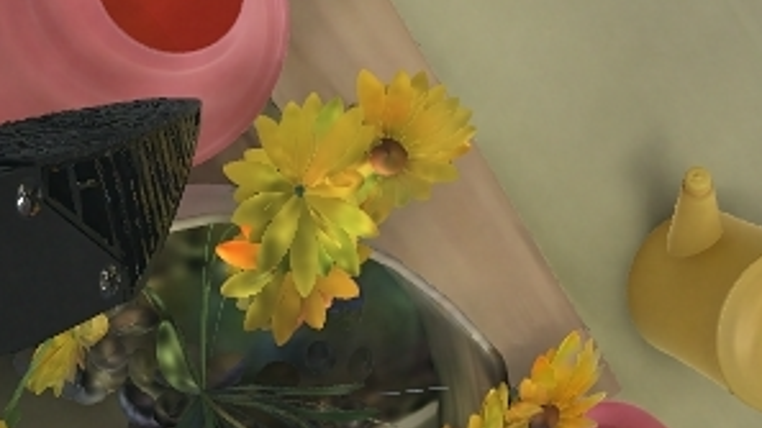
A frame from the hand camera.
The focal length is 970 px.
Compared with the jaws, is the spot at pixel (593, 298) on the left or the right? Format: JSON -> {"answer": "right"}
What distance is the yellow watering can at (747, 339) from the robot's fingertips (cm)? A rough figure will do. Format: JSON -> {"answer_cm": 39}
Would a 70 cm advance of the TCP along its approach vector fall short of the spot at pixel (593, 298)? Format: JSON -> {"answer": false}
